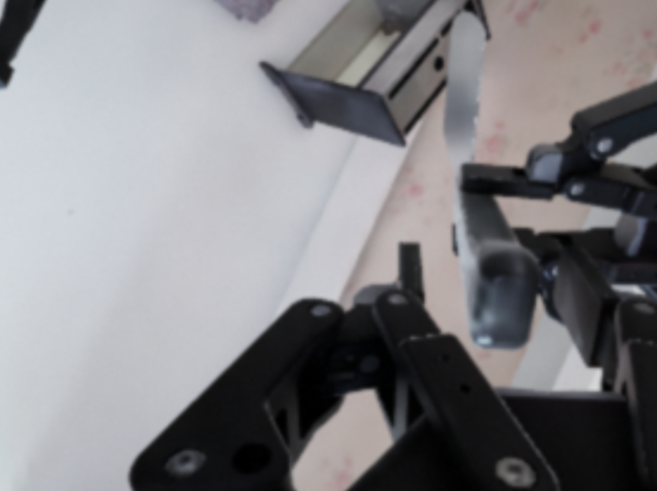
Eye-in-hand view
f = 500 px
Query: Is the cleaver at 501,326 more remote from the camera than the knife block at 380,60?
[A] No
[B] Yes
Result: [A] No
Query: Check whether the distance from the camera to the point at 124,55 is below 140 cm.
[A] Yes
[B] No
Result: [A] Yes
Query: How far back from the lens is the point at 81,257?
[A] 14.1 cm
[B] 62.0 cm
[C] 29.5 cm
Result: [B] 62.0 cm
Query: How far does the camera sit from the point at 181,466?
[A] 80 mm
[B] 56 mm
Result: [A] 80 mm
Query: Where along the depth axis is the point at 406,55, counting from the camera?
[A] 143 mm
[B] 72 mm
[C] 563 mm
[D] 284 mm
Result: [C] 563 mm
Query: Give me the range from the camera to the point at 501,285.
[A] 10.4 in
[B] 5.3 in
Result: [B] 5.3 in
